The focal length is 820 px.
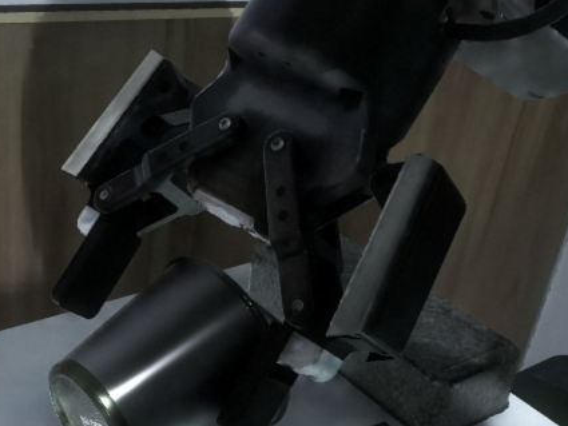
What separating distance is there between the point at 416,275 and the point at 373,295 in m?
0.020

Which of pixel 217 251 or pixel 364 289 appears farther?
pixel 217 251

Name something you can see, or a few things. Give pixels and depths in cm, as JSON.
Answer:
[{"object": "dark cup", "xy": [139, 382], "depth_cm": 26.1}]

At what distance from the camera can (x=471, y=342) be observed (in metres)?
0.340

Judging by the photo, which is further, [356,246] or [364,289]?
[356,246]

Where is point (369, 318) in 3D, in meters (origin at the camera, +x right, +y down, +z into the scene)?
(0.025, 0.031, 0.239)

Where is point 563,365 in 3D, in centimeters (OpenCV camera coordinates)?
(15.9, 8.7, 47.3)

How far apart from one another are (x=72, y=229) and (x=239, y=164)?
29.7 cm

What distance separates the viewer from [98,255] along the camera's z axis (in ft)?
1.026

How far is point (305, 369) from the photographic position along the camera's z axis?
0.252 m

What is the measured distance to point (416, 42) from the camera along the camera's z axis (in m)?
0.277

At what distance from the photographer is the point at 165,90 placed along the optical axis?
0.325 meters

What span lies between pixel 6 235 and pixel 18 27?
0.453 feet

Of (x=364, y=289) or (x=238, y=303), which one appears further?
(x=238, y=303)

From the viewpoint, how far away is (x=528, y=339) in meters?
0.968

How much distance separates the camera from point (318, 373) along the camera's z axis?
25.6 centimetres

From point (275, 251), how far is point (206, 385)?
0.050 meters

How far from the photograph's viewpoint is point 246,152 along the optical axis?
0.292m
